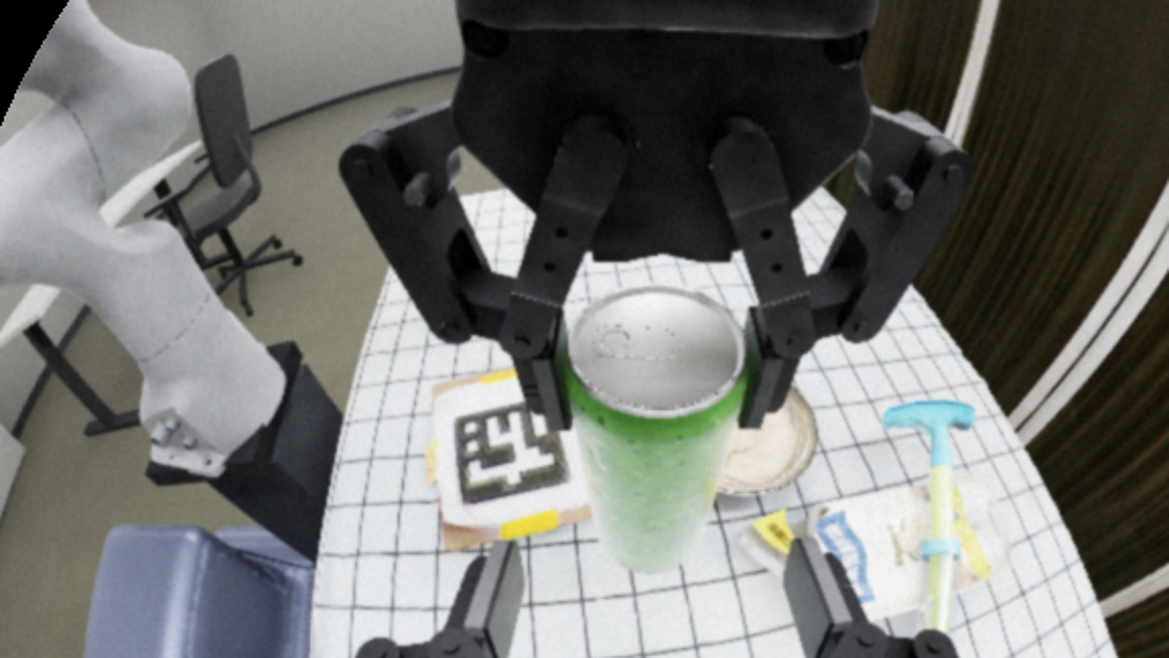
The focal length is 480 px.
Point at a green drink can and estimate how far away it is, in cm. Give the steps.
Position in the image: (668, 462)
Edges: (574, 428), (734, 428)
Size in the image = 734 − 574 = 160 px
True size ≈ 4.9 cm
Depth = focal length × true size ÷ size in the image = 480 × 4.9 ÷ 160 = 14.7 cm
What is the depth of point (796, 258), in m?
0.09
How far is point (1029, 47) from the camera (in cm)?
41.8
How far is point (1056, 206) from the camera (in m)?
0.47
